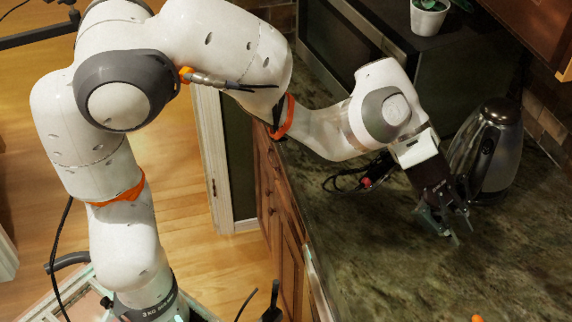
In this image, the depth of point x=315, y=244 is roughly 1093 mm.
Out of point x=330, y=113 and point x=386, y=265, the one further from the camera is point x=386, y=265.
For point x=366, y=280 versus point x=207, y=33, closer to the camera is point x=207, y=33.
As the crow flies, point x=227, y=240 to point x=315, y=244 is 1173 mm.
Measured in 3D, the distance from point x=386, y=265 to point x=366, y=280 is 57 mm.
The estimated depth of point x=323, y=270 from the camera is 1050 mm.
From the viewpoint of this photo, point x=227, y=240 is 2210 mm away.
